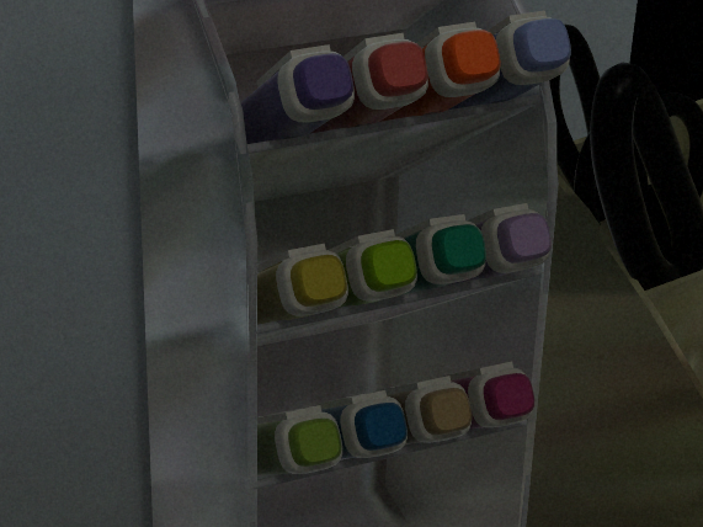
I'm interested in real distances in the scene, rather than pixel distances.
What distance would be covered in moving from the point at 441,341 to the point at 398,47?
5.88 inches

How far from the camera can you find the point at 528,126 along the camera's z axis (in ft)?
1.469

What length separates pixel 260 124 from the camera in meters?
0.415

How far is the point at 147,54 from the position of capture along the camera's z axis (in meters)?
0.472

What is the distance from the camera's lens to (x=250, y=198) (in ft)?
1.365

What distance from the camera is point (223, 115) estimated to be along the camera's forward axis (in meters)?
0.418

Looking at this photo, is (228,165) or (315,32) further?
(315,32)

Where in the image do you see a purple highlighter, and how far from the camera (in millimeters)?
(294, 102), 391 millimeters

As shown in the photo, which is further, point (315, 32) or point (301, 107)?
point (315, 32)

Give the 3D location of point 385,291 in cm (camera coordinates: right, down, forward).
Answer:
(0.8, 0.6, 42.5)

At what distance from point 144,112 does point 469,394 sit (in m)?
0.111

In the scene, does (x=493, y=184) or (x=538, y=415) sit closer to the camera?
(x=493, y=184)

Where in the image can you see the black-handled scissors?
(648,237)

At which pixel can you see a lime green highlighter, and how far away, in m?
(296, 440), 0.440 m

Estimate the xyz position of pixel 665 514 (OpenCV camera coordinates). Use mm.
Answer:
(84, 67, 502)

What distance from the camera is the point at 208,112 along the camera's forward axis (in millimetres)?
429

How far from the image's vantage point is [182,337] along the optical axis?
0.491 meters

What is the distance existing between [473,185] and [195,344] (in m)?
0.082

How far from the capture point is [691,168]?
54.3cm

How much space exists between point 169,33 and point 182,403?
10.8 cm
